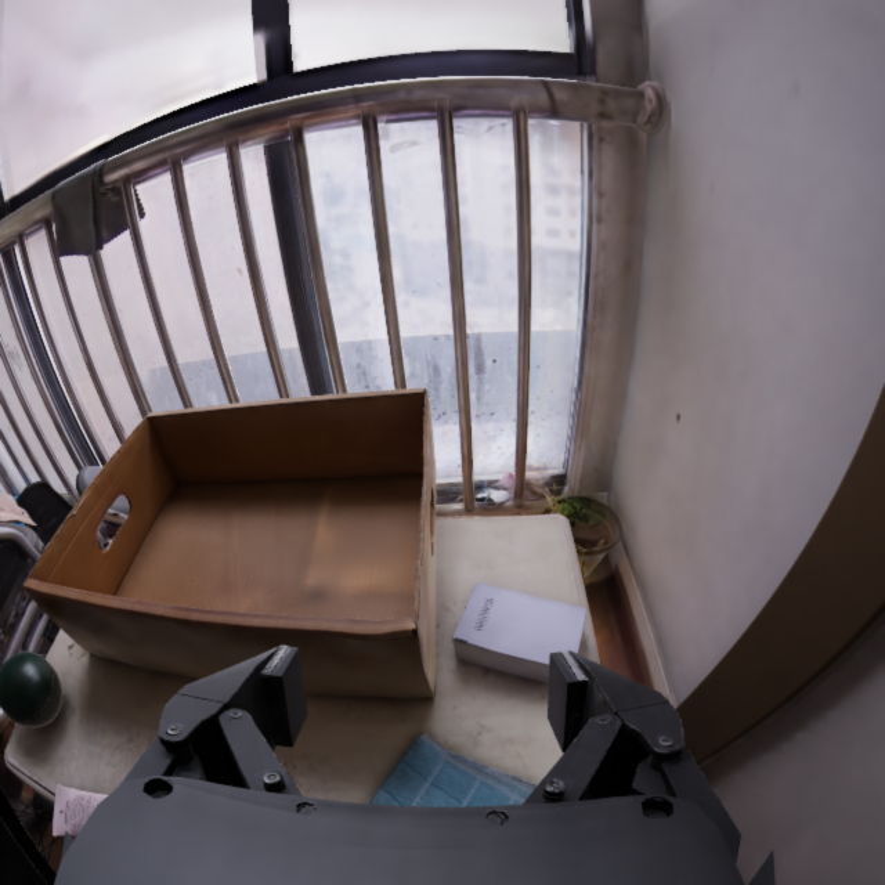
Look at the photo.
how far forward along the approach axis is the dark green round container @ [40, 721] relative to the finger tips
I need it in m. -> The dark green round container @ [40, 721]: 0.081 m.
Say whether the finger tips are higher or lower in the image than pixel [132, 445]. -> The finger tips are lower in the image.
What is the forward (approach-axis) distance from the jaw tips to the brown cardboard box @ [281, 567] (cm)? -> Around 25.9 cm forward.
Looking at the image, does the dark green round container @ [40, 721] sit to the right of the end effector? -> No
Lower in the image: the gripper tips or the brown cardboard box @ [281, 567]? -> The gripper tips are lower in the image.
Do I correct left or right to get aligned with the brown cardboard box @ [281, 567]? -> Left, no doubt.
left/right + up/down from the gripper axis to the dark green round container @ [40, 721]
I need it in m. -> The in-plane displacement from the gripper axis to the dark green round container @ [40, 721] amounts to 0.349 m left and 0.167 m down.
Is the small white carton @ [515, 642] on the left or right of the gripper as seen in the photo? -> Right, no doubt.
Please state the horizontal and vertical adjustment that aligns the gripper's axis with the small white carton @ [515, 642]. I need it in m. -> It's 0.057 m right and 0.062 m down in the gripper's frame.
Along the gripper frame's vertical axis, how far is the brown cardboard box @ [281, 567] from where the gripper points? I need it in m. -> In the gripper's frame, the vertical correction needed to align with the brown cardboard box @ [281, 567] is 0.037 m down.
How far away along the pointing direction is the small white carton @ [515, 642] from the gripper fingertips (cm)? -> Roughly 15.8 cm.
